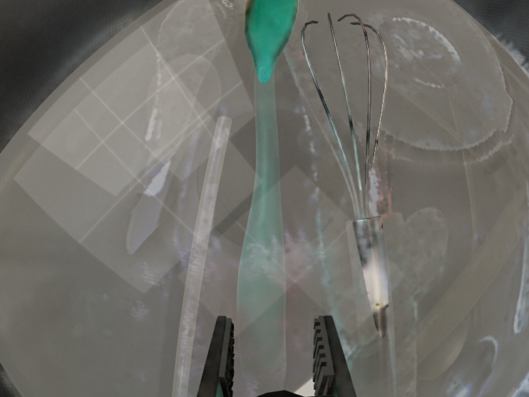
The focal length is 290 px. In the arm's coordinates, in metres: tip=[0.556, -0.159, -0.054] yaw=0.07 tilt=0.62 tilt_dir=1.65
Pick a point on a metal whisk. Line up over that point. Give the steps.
Metal whisk: at (369, 231)
Going straight down, the gripper lands at: (273, 314)
Gap right in the picture ~ 0.040 m
Gap up in the picture ~ 0.039 m
Picture right, in the arm's axes = (cos(yaw), sin(yaw)) = (cos(0.07), sin(0.07)) = (0.998, 0.070)
Picture up, in the arm's axes = (-sin(yaw), cos(yaw)) = (-0.070, 0.998)
Move = gap right * picture right + gap up * picture up = 0.040 * (0.998, 0.070) + 0.039 * (-0.070, 0.998) = (0.037, 0.042) m
New position = tip + move = (0.556, -0.159) + (0.037, 0.042) = (0.593, -0.117) m
Distance to move = sqrt(0.037**2 + 0.042**2) = 0.056 m
Lined up before the move (within 0.02 m)? 0.056 >= 0.02, so no
